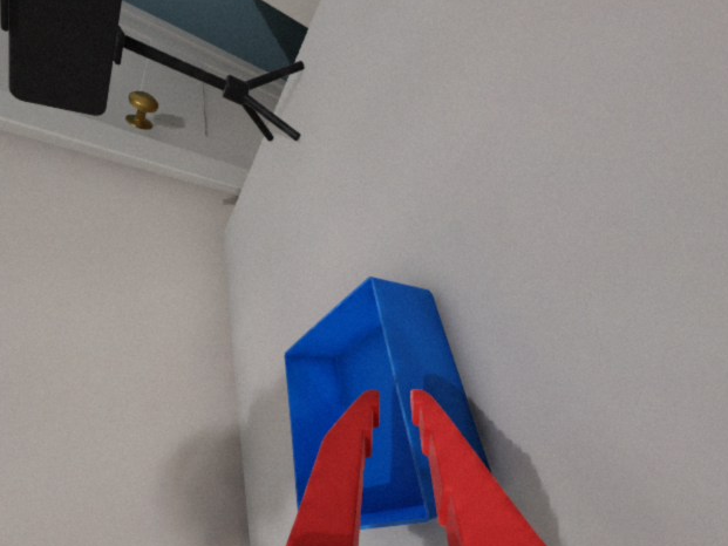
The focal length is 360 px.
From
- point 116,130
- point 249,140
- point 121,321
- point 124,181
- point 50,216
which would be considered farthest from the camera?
point 249,140

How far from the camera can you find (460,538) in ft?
0.266

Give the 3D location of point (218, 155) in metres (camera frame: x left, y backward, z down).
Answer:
(0.321, -0.806, -0.261)

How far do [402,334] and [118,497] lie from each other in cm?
33.2

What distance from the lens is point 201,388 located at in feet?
1.436

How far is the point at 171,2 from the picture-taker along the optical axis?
47.05 inches

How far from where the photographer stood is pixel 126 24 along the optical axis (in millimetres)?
1026

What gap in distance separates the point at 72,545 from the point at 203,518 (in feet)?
0.327

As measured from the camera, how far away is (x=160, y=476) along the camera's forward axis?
0.357m

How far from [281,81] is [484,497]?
1.551 meters

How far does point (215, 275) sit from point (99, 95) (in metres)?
0.281

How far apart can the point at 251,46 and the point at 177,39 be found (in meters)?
0.281

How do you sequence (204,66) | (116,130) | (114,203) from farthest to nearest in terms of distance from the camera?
(204,66), (116,130), (114,203)

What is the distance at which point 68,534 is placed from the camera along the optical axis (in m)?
0.299

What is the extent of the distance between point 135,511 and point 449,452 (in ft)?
1.195

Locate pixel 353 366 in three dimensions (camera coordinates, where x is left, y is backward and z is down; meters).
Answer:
(0.007, -0.258, 0.066)

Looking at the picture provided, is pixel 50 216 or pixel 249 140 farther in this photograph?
pixel 249 140

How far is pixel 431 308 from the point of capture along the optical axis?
203mm

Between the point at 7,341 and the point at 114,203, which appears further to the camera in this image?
the point at 114,203

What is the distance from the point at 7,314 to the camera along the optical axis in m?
0.386

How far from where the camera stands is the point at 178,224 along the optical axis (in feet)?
2.000

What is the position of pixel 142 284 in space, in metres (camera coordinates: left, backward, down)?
(0.300, -0.495, 0.015)
